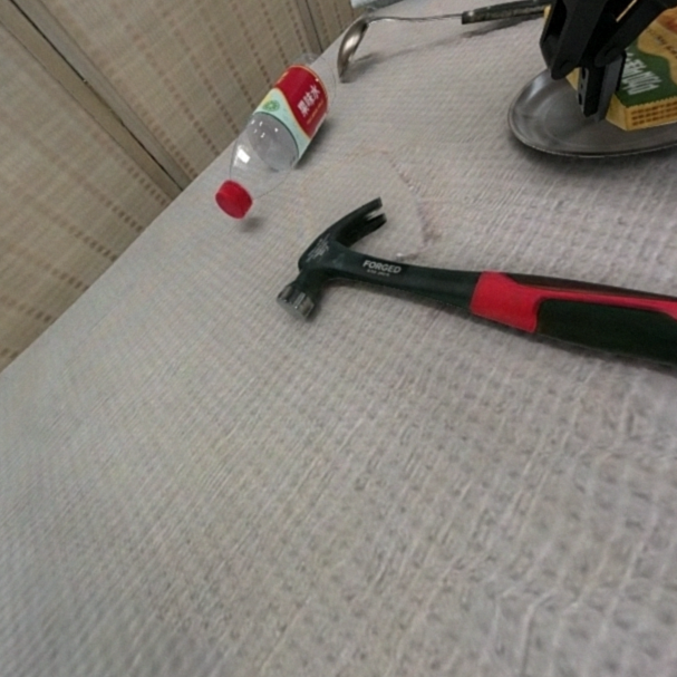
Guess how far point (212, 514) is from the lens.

I'd say 171 mm.

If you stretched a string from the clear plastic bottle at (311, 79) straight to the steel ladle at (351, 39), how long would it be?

Roughly 113 mm in a straight line.

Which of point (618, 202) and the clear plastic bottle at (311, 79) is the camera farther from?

The clear plastic bottle at (311, 79).

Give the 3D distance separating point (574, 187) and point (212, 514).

Somewhere around 316 mm.

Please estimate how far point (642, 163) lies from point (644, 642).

246 mm or so.

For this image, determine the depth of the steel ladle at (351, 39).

It's roughly 360 mm from the lens.

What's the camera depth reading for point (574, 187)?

That's 183 mm.

